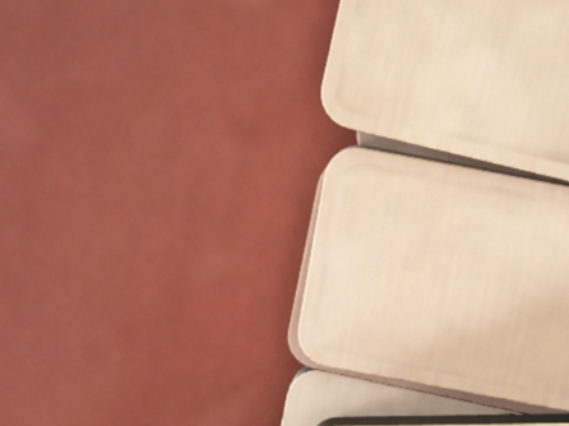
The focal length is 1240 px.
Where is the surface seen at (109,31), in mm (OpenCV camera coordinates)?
(-25, -26, 184)

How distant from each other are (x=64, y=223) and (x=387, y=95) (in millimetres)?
62

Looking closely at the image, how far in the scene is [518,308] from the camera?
0.512ft

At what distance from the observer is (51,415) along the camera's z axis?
19.3 centimetres

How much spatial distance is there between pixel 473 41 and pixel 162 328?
6.9 centimetres

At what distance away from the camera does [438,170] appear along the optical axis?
0.155m

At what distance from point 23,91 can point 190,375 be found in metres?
0.048

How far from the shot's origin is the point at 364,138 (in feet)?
0.527

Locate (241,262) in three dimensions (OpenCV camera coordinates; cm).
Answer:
(-0.6, 0.7, 18.6)

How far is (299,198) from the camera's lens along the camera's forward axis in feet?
0.603

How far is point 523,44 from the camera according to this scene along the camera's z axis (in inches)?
5.78

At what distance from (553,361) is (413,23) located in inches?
1.82

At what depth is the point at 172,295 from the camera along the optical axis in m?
0.188

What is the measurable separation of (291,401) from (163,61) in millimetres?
53

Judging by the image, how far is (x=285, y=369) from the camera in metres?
0.188

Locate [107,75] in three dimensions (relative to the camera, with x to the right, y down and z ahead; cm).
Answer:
(-2.5, -2.0, 18.5)

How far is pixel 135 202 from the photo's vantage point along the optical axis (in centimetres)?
18.7
